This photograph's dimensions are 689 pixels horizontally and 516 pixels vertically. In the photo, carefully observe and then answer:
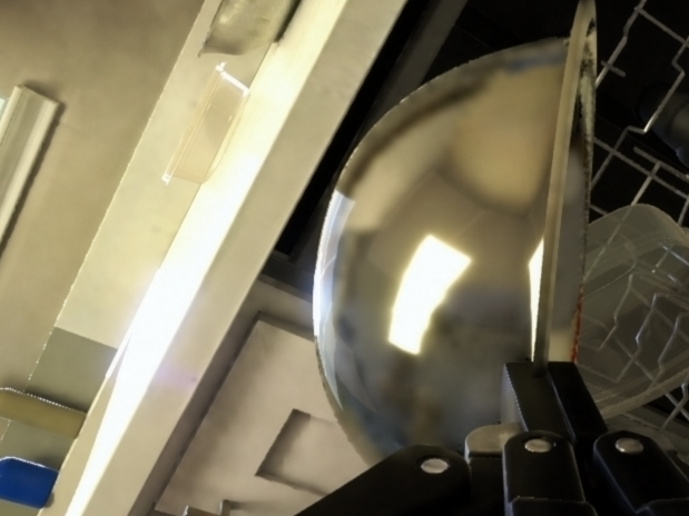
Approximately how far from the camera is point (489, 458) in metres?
0.128

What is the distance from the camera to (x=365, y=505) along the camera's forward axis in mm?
107

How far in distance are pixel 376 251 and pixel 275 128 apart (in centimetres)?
39.1

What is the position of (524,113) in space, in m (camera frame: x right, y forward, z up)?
(0.046, 0.180, 0.037)

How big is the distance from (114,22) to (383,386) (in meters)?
1.065

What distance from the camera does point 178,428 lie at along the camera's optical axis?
681mm

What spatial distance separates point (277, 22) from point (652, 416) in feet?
2.133

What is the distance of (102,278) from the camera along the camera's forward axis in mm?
1252

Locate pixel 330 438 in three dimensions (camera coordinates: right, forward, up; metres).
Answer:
(-0.013, 0.689, -0.172)

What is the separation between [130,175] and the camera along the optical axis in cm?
118.9

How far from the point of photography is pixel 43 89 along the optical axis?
45.34 inches

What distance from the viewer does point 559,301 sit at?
0.331 m

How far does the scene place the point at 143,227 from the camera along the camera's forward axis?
4.014ft

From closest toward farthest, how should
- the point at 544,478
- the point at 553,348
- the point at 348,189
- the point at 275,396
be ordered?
the point at 544,478, the point at 348,189, the point at 553,348, the point at 275,396

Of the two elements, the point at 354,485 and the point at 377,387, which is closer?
the point at 354,485

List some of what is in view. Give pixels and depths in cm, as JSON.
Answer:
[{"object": "clear container", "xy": [218, 100], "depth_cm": 100.1}, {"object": "olive-brown bottle", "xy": [3, 400], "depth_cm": 126.6}, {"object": "silver bowl", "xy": [484, 209], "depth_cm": 17.3}]

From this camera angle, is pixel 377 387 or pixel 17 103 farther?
pixel 17 103

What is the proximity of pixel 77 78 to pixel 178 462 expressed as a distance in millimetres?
702
